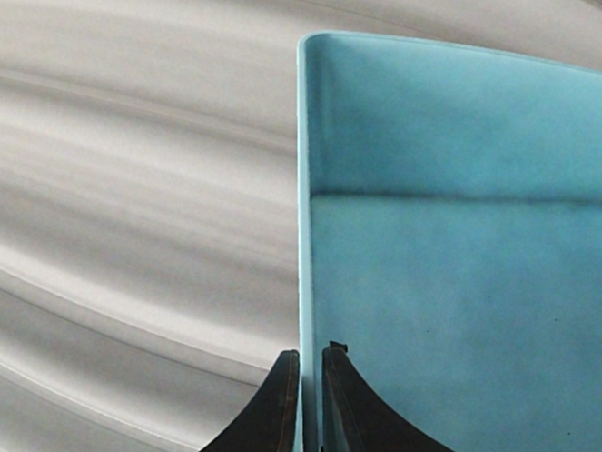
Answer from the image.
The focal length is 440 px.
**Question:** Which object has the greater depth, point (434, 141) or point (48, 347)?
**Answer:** point (48, 347)

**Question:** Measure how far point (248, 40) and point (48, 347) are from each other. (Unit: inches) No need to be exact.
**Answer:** 13

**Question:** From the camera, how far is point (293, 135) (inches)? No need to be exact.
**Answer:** 17

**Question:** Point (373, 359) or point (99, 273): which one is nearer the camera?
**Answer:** point (373, 359)

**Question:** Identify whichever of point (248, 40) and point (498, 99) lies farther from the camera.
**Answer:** point (248, 40)

